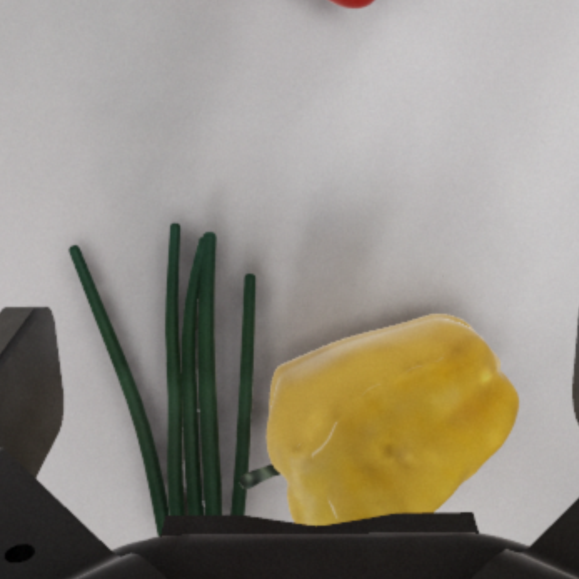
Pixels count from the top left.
Q: Ranking the yellow bell pepper at [377, 399] and the green onion at [209, 444] by distance from the camera, which comes out farther?
A: green onion
Q: Ranking the point at [291, 541] and the point at [541, 174] by distance from the camera, which comes out farther?
A: point at [541, 174]
Q: How far is the yellow bell pepper at [377, 399] away from the point at [94, 17]? In m, please. Just the number.
A: 0.163
Q: Give me the range from the camera to the point at [531, 64]. In m, please. Just the number.
A: 0.320
Q: Looking at this photo, what's the depth of the point at [191, 162]? In m, please. Just the number.
A: 0.335
Q: What distance separates the point at [94, 17] from the camera? In m, please. Just the number.
A: 0.316
Q: From where this photo was taken, how far away is the point at [386, 187]? In m, please. Just the number.
A: 0.337
Q: Could you estimate how far the point at [217, 104] is from the camera? In m, please. Just the number.
A: 0.327
